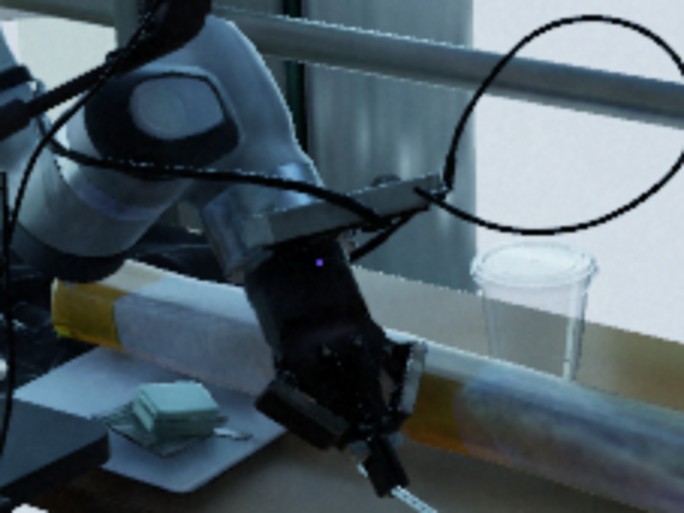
Tell me the distance from the camera to the long wrapped roll @ (555, 426).
A: 1.9 m B: 0.9 m C: 4.1 m
Answer:
A
From this vantage point, how far off is the banknotes @ (140, 436)?
A: 4.1 m B: 2.0 m C: 0.9 m D: 0.4 m
Answer:
B
Checking: how far is the small mint-green block @ (197, 405) from my camera right now?
A: 2.0 m B: 4.0 m
Answer:
A
Camera distance of the spot at pixel (296, 366)?
A: 0.3 m B: 1.0 m C: 0.5 m D: 1.9 m
Answer:
D
Estimate the distance from the camera to the spot at pixel (167, 454).
A: 2.0 m B: 3.6 m
Answer:
A
camera to the spot at pixel (109, 221) distance pls
A: 1.9 m B: 1.3 m
Answer:
A
